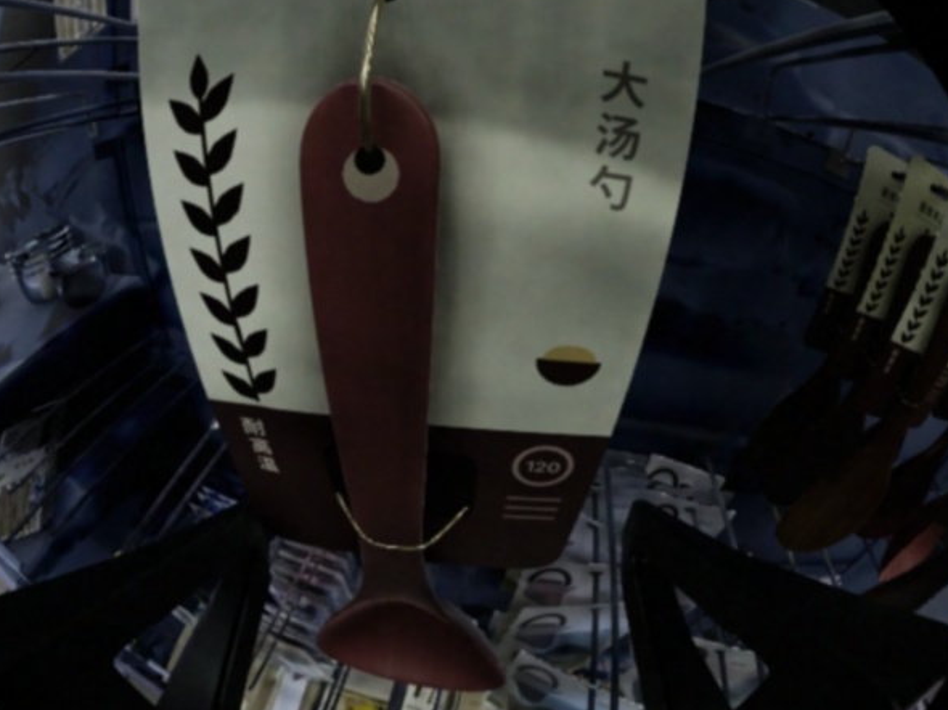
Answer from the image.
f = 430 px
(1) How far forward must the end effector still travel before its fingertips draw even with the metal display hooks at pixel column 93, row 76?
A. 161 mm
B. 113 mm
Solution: B.
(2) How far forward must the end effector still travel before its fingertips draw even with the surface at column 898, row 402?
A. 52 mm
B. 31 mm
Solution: A.
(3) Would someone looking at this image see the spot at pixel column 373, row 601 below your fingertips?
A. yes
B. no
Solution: A.
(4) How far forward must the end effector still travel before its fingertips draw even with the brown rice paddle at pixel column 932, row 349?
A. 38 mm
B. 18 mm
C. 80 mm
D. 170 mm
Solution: A.
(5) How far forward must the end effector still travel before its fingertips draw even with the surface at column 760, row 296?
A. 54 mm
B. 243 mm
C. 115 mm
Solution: B.
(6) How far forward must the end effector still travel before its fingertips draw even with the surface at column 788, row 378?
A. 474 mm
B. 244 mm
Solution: B.
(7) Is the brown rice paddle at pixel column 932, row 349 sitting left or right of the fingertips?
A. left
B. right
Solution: B.
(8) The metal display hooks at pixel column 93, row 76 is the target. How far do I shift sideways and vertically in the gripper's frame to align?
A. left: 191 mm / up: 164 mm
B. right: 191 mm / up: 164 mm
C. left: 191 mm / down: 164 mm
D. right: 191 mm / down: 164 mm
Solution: A.
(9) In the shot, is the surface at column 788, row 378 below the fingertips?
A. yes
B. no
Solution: B.
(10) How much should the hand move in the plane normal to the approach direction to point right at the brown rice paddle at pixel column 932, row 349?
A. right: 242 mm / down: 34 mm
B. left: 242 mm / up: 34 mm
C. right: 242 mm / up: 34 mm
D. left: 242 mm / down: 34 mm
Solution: C.
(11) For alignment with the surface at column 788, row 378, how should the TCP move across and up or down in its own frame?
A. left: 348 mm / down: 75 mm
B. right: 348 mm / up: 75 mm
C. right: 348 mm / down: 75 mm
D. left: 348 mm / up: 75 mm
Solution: C.
